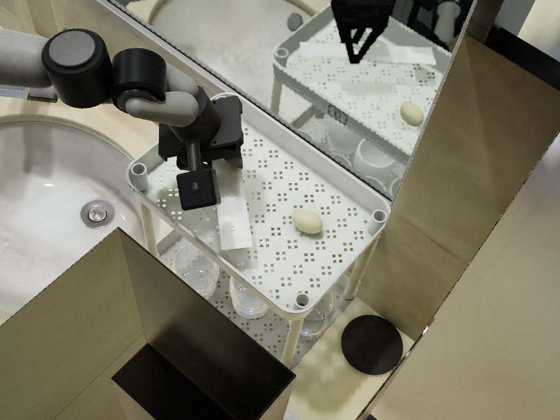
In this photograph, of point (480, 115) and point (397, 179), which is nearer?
point (480, 115)

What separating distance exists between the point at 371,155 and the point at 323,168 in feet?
0.218

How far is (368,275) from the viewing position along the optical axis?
37.78 inches

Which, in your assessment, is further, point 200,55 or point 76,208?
point 76,208

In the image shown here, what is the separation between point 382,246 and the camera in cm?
88.5

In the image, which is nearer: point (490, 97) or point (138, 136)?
point (490, 97)

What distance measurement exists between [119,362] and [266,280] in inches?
18.00

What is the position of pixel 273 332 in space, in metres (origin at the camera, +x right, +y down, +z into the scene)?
(-0.011, 0.192, 1.069)

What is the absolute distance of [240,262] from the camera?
0.859 metres

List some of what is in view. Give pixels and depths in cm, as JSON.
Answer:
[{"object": "black coaster", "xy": [383, 345], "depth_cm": 98.7}, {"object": "cream soap bar", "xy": [305, 217], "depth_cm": 86.8}]

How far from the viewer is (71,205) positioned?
1.341 meters

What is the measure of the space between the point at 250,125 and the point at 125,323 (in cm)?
63.0

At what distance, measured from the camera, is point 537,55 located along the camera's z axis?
569 mm

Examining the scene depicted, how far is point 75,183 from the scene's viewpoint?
1359 millimetres

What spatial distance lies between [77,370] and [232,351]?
0.100 meters

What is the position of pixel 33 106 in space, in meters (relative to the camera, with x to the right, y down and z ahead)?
(-0.452, -0.190, 1.268)

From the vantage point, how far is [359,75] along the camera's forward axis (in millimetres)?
824

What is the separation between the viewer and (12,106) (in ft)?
4.149
